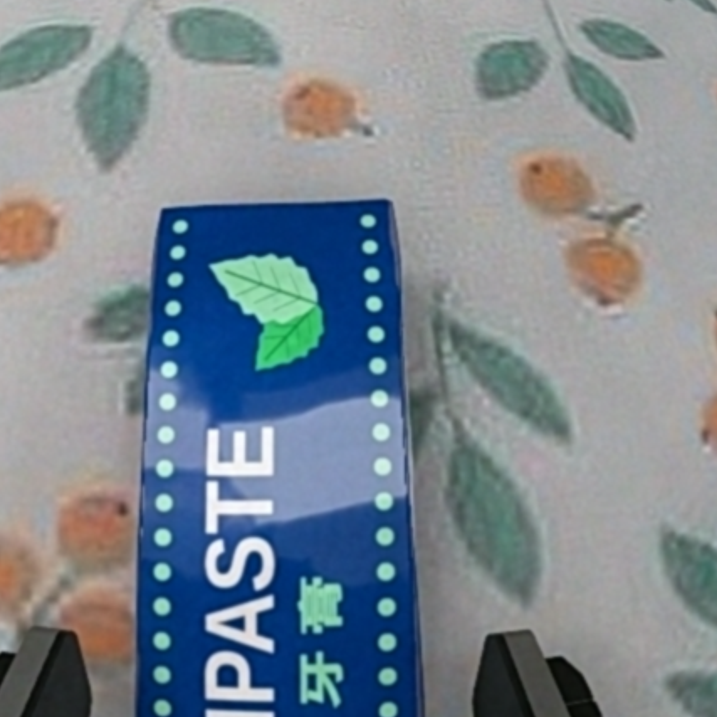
the blue toothpaste box @ (291, 385) distance from viewpoint: 5.0 inches.
viewer distance to point (172, 298): 5.1 inches.
distance camera to point (345, 662): 4.3 inches.
Distance (the blue toothpaste box @ (291, 385), point (251, 439)): 0.5 inches.
depth reading for point (247, 472): 4.7 inches.
